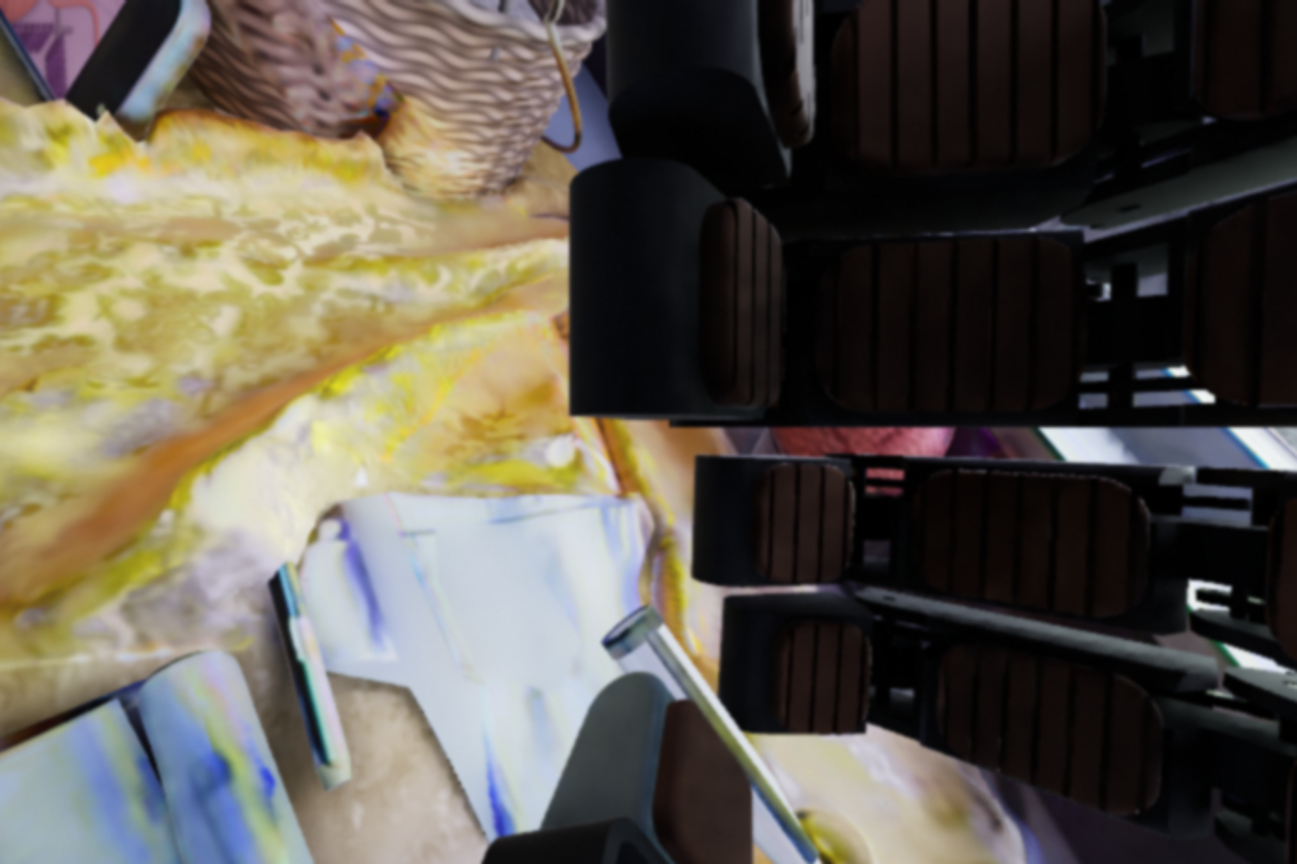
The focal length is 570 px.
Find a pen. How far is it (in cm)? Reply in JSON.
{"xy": [327, 721], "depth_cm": 15.3}
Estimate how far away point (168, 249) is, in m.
0.232
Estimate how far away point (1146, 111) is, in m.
0.061
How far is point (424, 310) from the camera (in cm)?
27.6
